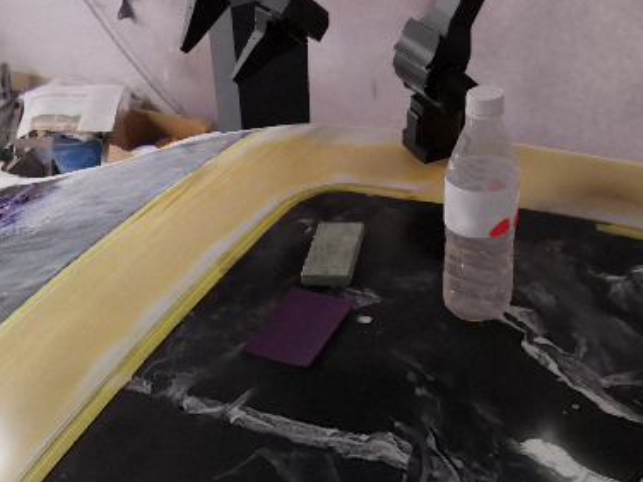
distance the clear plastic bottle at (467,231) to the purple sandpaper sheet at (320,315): 17.9 centimeters
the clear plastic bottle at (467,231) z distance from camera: 83.1 centimeters
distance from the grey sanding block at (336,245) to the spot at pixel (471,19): 31.6 centimeters
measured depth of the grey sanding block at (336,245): 100.3 centimeters
